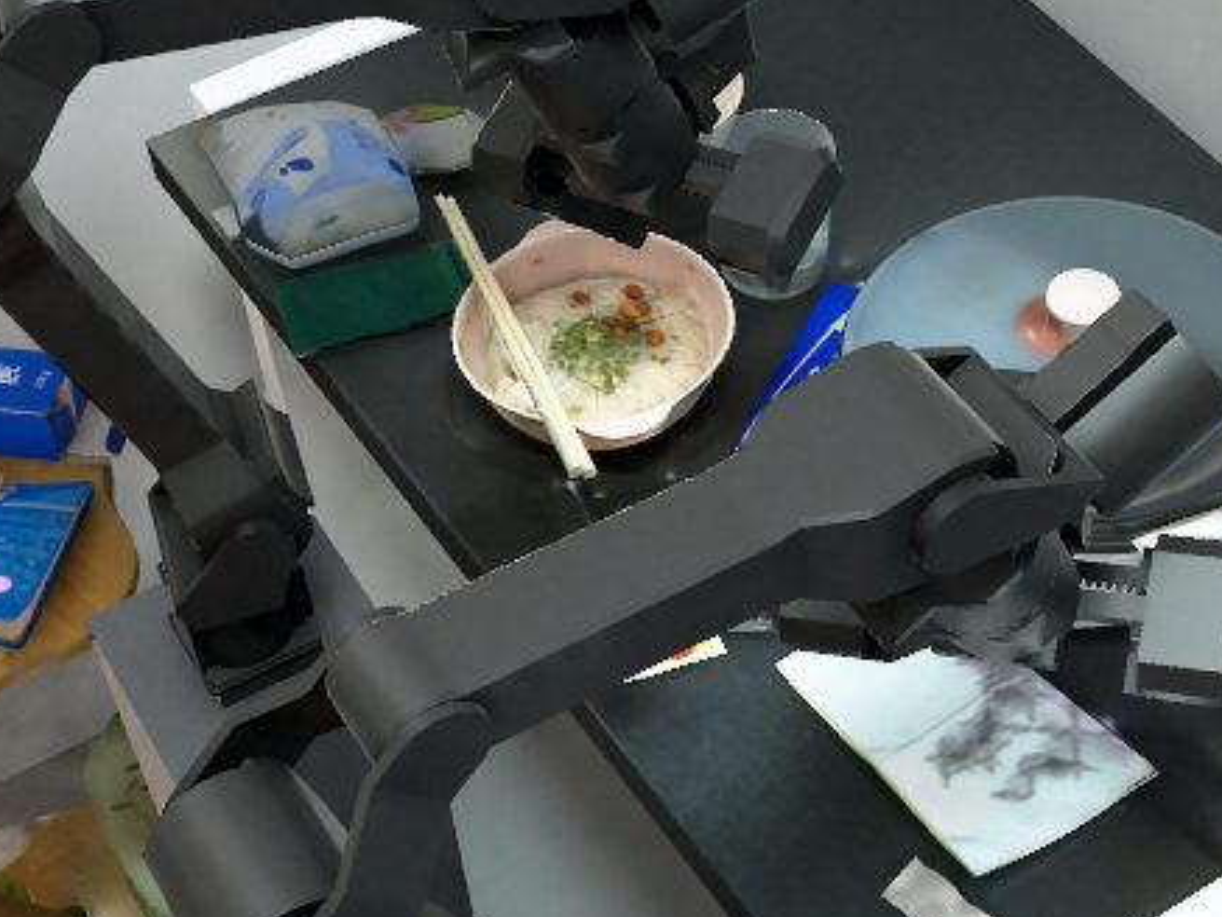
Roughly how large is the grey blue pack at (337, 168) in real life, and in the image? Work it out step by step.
Physical span ≈ 10.4 cm
Endpoints: (237, 201), (396, 150)
Span in pixels = √((396 − 237)² + (201 − 150)²) = 167 px
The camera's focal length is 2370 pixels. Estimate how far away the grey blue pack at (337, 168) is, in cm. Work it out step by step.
Distance from the camera = focal length × physical span ÷ span in pixels = 2370 × 10.4 ÷ 167 = 147.6 cm
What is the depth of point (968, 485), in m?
0.757
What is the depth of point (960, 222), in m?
1.285
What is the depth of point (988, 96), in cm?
153.1
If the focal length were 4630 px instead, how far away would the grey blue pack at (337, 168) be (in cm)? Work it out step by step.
Distance from the camera = focal length × physical span ÷ span in pixels = 4630 × 10.4 ÷ 167 = 288.3 cm
